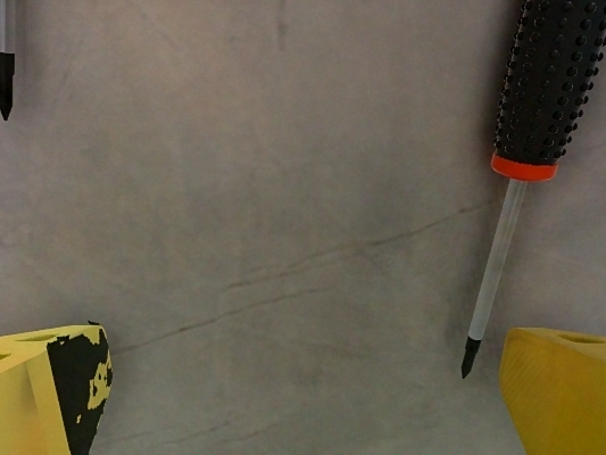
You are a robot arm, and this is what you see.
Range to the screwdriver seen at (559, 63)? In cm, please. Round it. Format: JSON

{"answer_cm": 7}

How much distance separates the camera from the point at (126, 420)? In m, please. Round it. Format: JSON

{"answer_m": 0.12}

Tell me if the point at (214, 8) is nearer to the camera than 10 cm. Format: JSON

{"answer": true}

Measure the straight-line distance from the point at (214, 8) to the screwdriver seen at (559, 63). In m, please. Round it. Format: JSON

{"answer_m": 0.06}

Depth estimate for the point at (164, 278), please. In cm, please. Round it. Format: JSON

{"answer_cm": 10}

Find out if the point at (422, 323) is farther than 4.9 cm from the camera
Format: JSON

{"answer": true}

